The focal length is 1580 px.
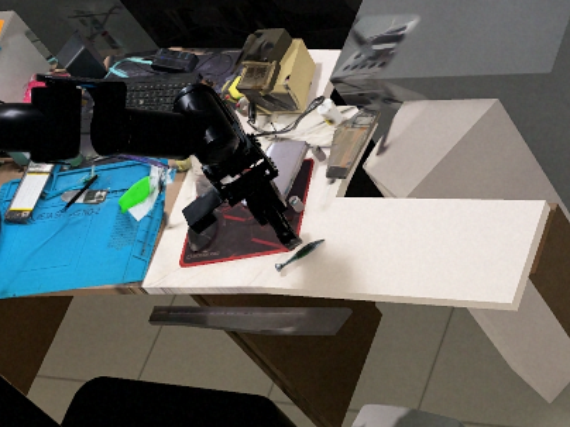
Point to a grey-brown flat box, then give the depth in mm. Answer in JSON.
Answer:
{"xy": [356, 127], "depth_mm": 2914}

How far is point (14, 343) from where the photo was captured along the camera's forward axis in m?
4.005

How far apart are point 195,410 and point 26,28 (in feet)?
2.968

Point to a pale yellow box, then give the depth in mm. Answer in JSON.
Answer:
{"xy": [264, 54], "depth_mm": 2987}

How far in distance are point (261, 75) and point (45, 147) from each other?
2.279 ft

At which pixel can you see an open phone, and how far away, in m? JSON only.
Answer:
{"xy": [28, 189], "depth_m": 3.271}

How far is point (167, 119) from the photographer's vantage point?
8.063ft

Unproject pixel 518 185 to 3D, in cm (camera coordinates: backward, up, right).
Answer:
(-293.0, 5.2, 43.3)

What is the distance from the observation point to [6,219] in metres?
3.251

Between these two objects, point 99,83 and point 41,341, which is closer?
point 99,83

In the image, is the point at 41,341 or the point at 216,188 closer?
the point at 216,188

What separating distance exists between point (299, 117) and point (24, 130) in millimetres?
673

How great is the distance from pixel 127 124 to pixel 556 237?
74.4cm

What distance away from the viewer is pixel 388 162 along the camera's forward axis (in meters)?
2.842

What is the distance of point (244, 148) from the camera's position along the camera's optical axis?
2570 millimetres

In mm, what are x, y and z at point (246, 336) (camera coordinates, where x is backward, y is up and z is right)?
(-3201, -249, -79)

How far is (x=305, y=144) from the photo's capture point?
290.2 cm

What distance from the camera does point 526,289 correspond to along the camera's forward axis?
10.065 ft

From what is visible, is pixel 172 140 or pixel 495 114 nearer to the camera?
pixel 172 140

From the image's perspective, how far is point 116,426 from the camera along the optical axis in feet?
11.537
